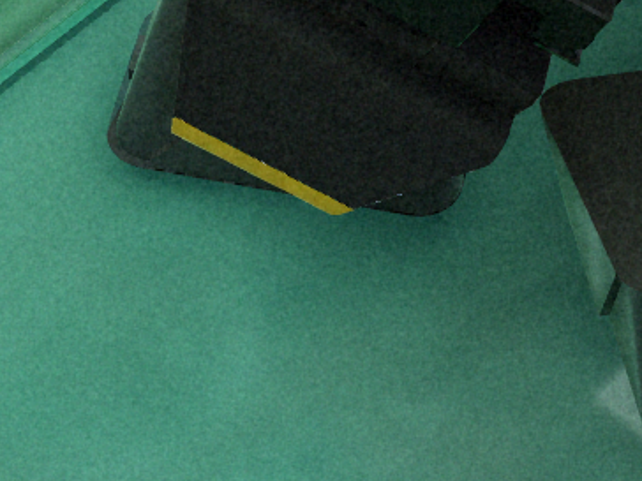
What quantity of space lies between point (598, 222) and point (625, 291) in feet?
0.043

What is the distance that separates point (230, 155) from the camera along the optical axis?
21.93 inches

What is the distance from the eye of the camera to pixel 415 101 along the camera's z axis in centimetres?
53.5

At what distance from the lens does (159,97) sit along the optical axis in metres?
0.594

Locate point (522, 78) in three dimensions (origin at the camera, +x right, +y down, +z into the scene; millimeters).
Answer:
(33, -27, 531)

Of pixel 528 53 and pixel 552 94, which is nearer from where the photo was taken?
pixel 528 53

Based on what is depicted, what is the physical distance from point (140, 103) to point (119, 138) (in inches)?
0.48

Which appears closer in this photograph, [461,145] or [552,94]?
[461,145]

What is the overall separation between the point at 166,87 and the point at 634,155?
8.8cm

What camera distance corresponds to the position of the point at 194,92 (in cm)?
54.5

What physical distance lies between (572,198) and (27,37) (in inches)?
4.66

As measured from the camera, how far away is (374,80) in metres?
0.533

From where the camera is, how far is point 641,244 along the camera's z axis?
545 mm

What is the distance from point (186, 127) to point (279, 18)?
35 mm

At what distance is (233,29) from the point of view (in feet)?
1.734

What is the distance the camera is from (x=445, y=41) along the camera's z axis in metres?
0.514

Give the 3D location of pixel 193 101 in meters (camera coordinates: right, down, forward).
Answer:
(-0.022, -0.024, 0.547)

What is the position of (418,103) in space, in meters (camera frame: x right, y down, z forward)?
(0.016, -0.023, 0.535)

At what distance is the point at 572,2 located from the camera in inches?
19.98
